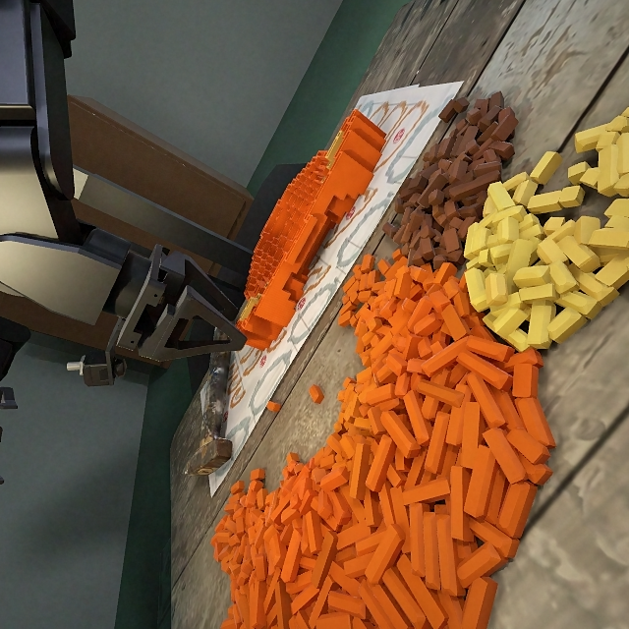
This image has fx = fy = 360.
Which is at a greater distance from the camera, point 223,480 or point 626,76?
=> point 223,480
Is the distance from the camera to the yellow block seen at 569,197 greater than the distance to point 504,603?
=> yes
Find the real distance, not the image one, between point 504,239 and the yellow block seen at 569,197. In mm, please. Digits only.
=> 32
please estimate depth for point 127,530
In mm, please. Digits only.
=> 1769
What is the distance between the camera and point 504,239 (mm)? Digits only.
=> 180
Out of point 103,533 and point 307,568, which one is the farther away?
=> point 103,533
Could you work out the distance between point 127,530 and point 307,568 (mm)? Digits only.
=> 2012
